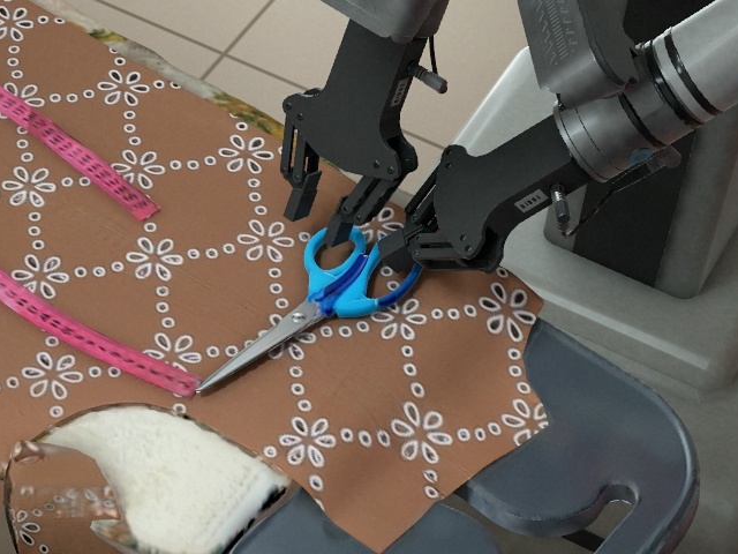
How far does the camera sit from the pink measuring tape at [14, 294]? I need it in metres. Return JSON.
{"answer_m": 1.28}

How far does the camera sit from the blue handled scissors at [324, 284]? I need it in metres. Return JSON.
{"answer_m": 1.28}

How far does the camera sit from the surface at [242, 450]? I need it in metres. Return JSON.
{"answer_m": 1.21}

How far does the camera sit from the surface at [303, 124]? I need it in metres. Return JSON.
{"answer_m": 1.27}

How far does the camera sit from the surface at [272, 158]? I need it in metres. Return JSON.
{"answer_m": 1.37}

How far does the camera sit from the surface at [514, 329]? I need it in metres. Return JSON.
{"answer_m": 1.29}

